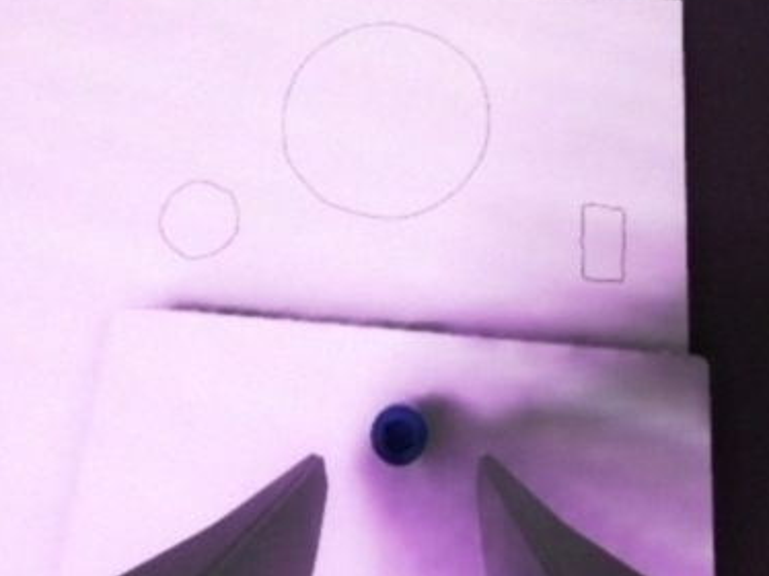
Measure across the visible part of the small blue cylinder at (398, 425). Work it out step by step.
Physical size ≈ 1.3 cm
Endpoints: (398, 401), (398, 466)
Size in pixels = 466 − 401 = 65 px
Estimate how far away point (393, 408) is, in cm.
10.6
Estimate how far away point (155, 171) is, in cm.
14.5
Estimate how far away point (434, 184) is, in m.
0.145
